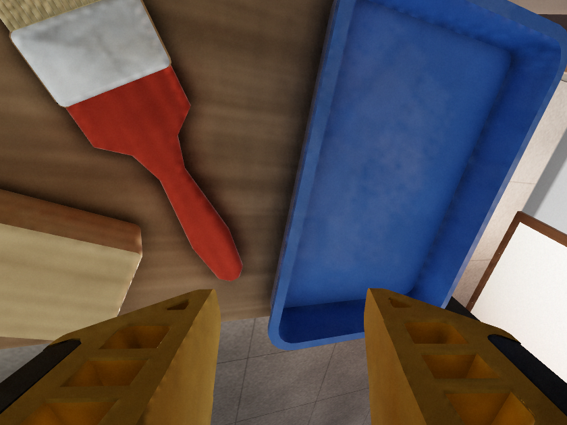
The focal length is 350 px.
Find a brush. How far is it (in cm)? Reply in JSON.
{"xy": [82, 31], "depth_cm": 13.4}
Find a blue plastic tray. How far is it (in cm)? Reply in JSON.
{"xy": [390, 179], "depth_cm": 25.2}
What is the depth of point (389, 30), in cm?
19.6
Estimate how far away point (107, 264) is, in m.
0.168
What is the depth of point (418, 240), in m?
0.299
